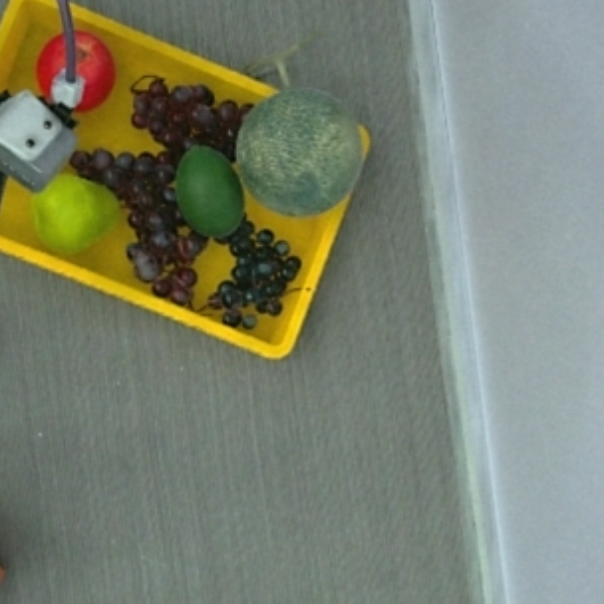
Operator: Is point (22, 416) at less than 2ft from the camera?
Robot: No.
Operator: Depth of the green melon near (302, 173) from the viewer? Tell me briefly.
Robot: Its depth is about 3.9ft.
Operator: I need to know: is the black grapes near (245, 275) over 8.3ft from the camera?
Robot: No.
